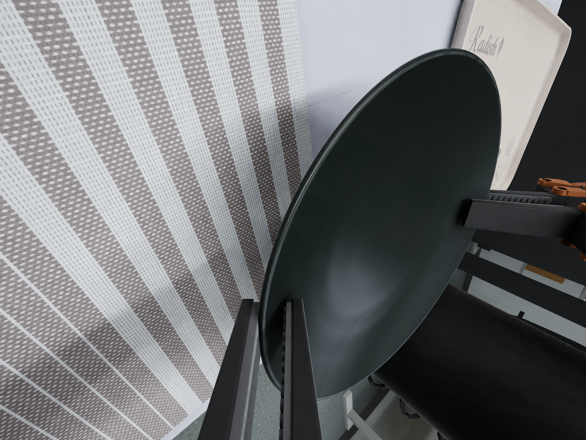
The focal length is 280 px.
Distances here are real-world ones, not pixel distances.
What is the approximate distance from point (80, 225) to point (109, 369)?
8.5 centimetres

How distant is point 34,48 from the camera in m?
0.092

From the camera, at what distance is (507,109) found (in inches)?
15.91

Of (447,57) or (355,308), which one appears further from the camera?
(355,308)

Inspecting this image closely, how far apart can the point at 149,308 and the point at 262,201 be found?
88mm

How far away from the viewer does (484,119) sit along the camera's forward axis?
0.171m

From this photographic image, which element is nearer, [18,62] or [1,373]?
[18,62]

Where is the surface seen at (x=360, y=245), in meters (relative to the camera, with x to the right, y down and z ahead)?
(0.038, 0.015, 0.161)

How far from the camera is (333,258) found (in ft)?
0.485

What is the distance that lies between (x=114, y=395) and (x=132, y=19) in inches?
7.39

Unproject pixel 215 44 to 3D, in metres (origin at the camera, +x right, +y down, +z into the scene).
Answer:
(-0.035, -0.079, 0.126)

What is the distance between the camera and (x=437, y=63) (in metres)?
0.116

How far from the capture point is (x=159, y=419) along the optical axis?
190 mm

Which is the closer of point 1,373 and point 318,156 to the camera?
point 318,156

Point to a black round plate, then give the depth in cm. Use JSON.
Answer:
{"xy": [369, 185], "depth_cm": 14.2}

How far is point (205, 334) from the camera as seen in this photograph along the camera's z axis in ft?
0.616

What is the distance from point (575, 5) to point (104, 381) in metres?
1.449

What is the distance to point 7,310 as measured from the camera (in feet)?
0.371
